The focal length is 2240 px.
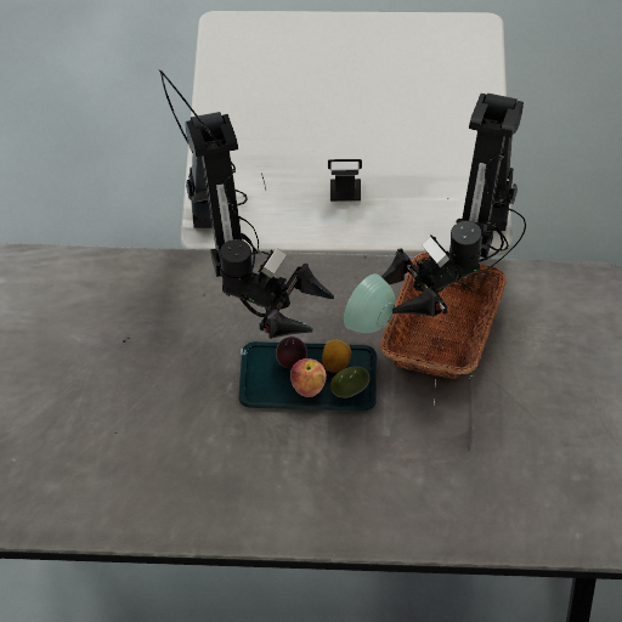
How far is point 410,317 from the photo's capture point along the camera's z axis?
455.1cm

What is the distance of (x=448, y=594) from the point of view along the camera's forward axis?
5.027 m

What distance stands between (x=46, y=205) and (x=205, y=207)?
122.9 cm

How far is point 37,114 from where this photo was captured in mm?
6041

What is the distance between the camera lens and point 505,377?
4.472 m

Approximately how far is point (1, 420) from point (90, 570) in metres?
0.774

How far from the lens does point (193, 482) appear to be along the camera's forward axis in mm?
4300

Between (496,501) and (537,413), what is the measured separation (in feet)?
0.762

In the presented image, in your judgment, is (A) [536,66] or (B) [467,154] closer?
(B) [467,154]

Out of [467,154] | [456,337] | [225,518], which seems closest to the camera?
[225,518]

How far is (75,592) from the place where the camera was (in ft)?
16.505

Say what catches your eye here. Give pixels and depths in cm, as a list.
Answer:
- green fruit (341, 382): 439.2 cm
- golden yellow fruit (335, 358): 443.7 cm
- teal bowl (360, 307): 429.0 cm
- dark purple fruit (288, 351): 443.4 cm

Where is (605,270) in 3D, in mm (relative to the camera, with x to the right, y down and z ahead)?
(613, -85, 4661)

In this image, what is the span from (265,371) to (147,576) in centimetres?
80.5

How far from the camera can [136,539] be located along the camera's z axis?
4212 mm

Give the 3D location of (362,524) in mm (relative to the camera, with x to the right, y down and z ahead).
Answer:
(98, 403, 4236)

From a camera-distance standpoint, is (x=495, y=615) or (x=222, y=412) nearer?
(x=222, y=412)

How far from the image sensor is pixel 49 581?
16.569 feet
